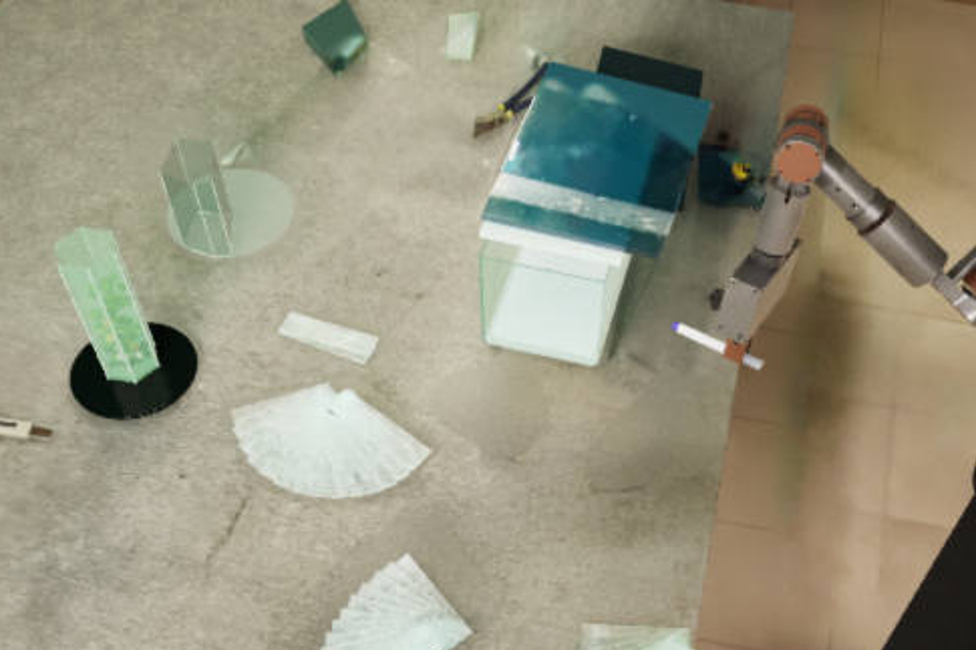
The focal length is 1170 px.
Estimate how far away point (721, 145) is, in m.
2.001
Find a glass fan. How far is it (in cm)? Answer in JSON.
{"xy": [379, 624], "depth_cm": 143.5}
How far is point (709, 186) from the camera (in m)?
1.939
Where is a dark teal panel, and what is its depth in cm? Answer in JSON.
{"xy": [572, 170], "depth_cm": 166.6}
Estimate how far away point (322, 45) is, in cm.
209.4
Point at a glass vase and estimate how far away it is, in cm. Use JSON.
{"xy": [87, 286], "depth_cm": 149.7}
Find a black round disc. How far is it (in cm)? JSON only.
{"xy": [89, 389], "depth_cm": 164.3}
